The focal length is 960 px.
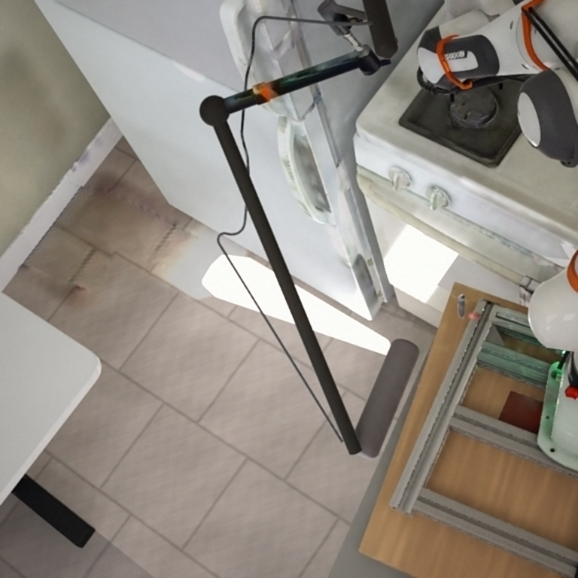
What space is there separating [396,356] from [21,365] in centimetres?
80.2

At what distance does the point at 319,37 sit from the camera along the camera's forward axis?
1.70 meters

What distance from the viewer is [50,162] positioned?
2.96 metres

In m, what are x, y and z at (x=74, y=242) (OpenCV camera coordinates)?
(-0.678, -0.147, 3.049)

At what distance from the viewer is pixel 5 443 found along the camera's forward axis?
1.96 m

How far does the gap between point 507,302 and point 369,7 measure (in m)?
0.64

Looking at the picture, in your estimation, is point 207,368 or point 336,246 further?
point 207,368

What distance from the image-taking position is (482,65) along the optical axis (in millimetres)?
1361

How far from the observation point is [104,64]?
2211 mm

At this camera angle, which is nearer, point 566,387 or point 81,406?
point 566,387

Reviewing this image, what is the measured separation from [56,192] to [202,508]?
111.2 centimetres

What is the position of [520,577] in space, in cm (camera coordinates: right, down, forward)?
(38.4, 47.9, 159.7)

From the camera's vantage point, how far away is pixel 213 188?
8.261ft

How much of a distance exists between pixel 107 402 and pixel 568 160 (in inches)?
74.62

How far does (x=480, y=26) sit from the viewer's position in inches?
58.79

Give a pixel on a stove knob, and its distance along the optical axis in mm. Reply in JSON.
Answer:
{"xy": [399, 177], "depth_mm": 1899}

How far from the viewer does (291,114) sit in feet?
5.84

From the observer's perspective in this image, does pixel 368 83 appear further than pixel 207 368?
No
